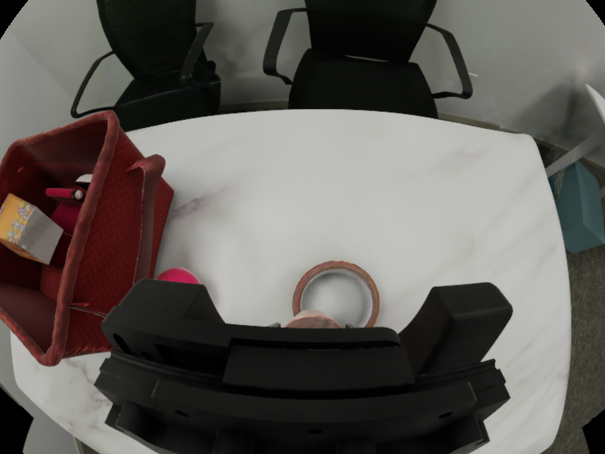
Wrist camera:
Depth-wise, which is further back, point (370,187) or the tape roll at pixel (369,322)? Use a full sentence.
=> Between point (370,187) and the tape roll at pixel (369,322), the one lying at greater depth is point (370,187).
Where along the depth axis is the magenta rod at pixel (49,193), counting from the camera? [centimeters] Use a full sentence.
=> Relative to the camera, the magenta rod at pixel (49,193) sits at a depth of 27.2 centimeters.
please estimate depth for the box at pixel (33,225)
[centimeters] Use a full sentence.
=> The range from the camera to the box at pixel (33,225) is 19.9 centimeters.
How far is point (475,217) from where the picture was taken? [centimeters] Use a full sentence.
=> The distance from the camera to point (475,217) is 31.1 centimeters.
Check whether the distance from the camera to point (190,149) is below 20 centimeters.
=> no
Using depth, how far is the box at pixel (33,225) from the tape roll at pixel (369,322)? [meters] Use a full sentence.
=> The distance of the box at pixel (33,225) from the tape roll at pixel (369,322) is about 0.459 meters.
